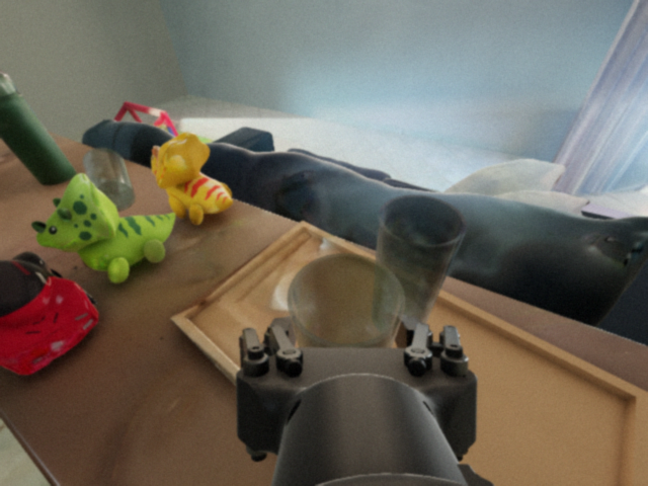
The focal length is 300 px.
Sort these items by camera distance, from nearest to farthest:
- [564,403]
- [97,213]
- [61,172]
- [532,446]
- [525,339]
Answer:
[532,446], [564,403], [525,339], [97,213], [61,172]

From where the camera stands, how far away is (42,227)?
1.118 feet

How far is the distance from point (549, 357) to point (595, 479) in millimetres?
97

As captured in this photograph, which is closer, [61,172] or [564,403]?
[564,403]

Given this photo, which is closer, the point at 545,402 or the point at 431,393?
the point at 431,393

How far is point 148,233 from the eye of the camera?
1.333 feet

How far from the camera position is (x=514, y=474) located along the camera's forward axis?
23.1 centimetres

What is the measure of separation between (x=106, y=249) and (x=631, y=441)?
56.3 centimetres

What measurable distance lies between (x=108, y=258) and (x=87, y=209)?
0.234ft

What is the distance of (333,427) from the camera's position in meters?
0.07

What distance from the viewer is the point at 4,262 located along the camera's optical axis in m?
0.33

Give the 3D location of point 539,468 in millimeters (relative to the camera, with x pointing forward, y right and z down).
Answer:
(233, 170, 178)

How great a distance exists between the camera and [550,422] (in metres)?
0.26

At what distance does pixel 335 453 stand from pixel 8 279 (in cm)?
42.4

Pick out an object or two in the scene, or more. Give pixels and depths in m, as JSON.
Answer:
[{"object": "green toy dinosaur", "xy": [124, 244], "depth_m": 0.389}, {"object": "yellow toy dinosaur", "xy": [166, 159], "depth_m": 0.426}, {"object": "green bottle", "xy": [16, 116], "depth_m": 0.525}]

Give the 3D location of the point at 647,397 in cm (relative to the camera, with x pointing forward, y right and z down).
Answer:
(26.1, 28.5, 13.6)

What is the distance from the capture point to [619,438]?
0.807 feet

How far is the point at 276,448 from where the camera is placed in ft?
0.32
